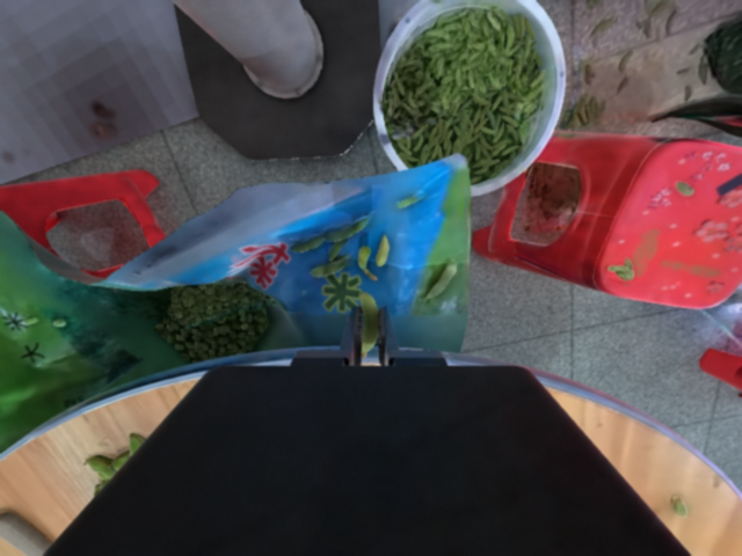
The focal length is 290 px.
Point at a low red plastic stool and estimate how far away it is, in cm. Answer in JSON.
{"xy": [625, 199], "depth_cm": 49.4}
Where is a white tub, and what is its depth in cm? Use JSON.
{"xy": [553, 49], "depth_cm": 59.8}
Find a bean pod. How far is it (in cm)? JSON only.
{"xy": [371, 334], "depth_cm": 19.9}
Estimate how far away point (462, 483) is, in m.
0.07
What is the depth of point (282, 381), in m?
0.11
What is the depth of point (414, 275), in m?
0.32
